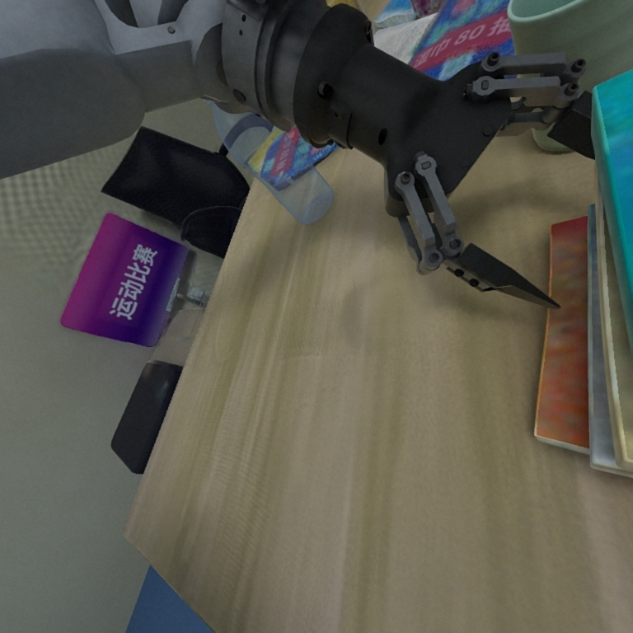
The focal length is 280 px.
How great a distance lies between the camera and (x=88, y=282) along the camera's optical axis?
4.306 ft

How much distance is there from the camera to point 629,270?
0.08 meters

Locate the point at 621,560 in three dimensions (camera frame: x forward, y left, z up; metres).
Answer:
(0.133, -0.146, -0.117)

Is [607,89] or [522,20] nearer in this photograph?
[607,89]

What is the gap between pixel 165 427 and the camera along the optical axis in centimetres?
46.5

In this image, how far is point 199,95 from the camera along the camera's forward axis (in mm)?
201

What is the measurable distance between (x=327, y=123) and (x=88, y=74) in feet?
0.46

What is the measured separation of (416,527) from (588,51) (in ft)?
1.06

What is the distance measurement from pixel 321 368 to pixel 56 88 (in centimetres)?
28.2

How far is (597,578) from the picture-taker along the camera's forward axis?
0.442ft

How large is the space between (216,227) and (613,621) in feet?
5.31

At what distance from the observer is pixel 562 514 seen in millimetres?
150

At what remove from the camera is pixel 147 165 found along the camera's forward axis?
137.5cm

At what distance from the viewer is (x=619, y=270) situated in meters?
0.09

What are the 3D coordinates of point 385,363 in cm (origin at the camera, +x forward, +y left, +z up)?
(25.7, -6.4, -4.3)

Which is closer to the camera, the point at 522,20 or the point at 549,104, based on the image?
the point at 549,104

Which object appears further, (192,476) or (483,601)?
(192,476)

